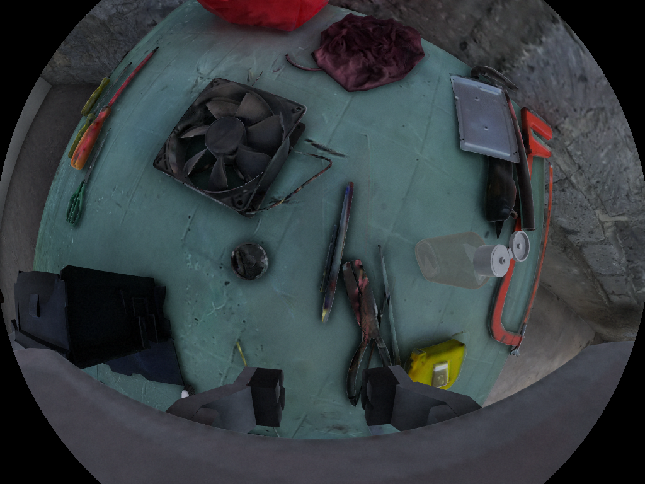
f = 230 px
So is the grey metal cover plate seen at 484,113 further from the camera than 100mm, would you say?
Yes
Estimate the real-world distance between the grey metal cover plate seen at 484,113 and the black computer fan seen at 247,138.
324mm
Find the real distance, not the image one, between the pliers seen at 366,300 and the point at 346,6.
506mm
